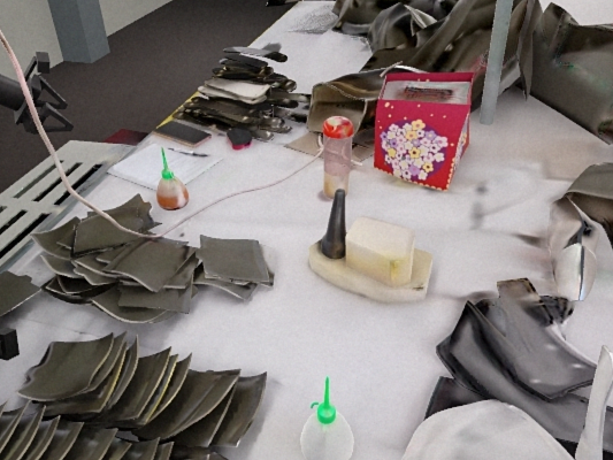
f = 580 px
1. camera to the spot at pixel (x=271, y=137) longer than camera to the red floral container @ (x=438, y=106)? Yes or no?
yes
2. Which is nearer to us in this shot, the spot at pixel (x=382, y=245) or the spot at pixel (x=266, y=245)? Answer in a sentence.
Weighing the spot at pixel (x=382, y=245) against the spot at pixel (x=266, y=245) for camera distance, the nearer is the spot at pixel (x=382, y=245).
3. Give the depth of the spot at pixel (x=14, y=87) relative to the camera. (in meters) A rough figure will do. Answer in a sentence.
Looking through the camera, the spot at pixel (x=14, y=87) is about 1.1 m away.
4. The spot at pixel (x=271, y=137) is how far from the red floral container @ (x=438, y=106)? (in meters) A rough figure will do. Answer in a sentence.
The distance of the red floral container @ (x=438, y=106) from the spot at pixel (x=271, y=137) is about 0.5 m.
